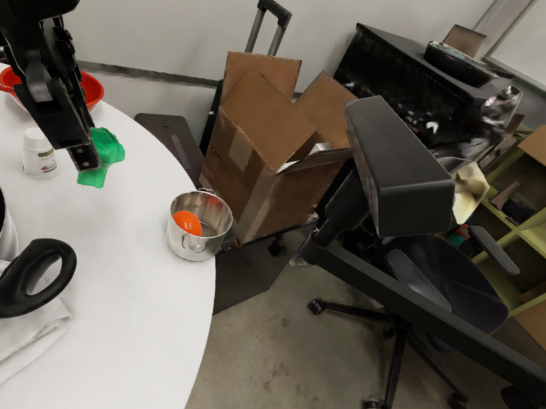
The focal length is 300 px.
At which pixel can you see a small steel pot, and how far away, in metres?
(211, 223), 0.506 metres

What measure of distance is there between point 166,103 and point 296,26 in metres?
0.660

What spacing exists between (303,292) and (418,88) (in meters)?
0.979

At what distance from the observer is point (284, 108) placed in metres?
0.646

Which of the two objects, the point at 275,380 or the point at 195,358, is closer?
the point at 195,358

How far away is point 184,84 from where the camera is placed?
1.260m

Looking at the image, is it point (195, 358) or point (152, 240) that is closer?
point (195, 358)

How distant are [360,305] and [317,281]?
230 mm

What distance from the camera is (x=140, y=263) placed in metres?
0.413

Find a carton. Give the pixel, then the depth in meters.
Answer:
[284, 171], 0.623 meters

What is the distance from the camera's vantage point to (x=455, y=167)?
112.5 centimetres

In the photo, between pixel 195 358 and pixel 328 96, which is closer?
pixel 195 358

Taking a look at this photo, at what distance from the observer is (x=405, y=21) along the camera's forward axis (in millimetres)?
1581

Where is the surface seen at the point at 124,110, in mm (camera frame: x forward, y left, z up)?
(1215, 628, 394)

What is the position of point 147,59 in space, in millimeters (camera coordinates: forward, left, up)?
(1103, 478, 552)

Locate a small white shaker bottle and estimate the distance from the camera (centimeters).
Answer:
(37, 153), 41.4 centimeters

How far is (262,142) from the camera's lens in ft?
2.178

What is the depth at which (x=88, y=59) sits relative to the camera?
100.8cm

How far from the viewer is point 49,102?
184 millimetres

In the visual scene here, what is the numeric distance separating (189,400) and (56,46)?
101.7 centimetres
